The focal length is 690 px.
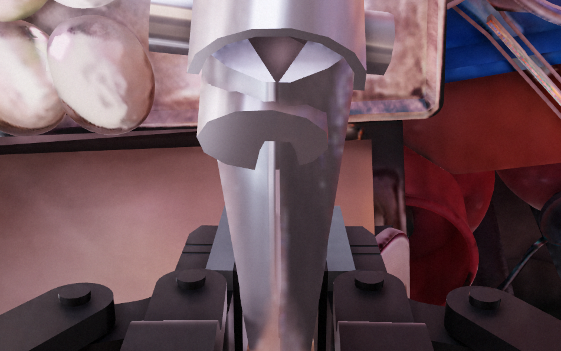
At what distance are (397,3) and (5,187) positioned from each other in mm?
337

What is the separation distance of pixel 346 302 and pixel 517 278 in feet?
5.124

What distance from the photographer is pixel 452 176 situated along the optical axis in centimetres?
94.9

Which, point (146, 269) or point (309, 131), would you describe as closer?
point (309, 131)

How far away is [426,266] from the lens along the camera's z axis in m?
0.999

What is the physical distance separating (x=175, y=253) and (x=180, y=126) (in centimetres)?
10.4

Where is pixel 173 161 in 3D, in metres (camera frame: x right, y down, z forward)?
(-0.086, -0.012, 0.555)

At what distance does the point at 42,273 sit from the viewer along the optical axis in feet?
1.602

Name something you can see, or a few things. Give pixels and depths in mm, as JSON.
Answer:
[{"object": "utensil", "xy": [530, 67], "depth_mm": 573}, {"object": "mottled rounded food", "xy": [117, 78], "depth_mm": 500}]

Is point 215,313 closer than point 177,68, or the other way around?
point 215,313

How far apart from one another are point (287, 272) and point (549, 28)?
585mm

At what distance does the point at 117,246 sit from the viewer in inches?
19.61

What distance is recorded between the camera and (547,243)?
137.9cm

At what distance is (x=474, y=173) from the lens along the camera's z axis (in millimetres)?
965

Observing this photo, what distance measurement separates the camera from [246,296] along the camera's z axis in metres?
0.097

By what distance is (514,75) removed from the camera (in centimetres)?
62.5

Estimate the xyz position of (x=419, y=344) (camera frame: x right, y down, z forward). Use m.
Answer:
(0.018, 0.022, 0.090)
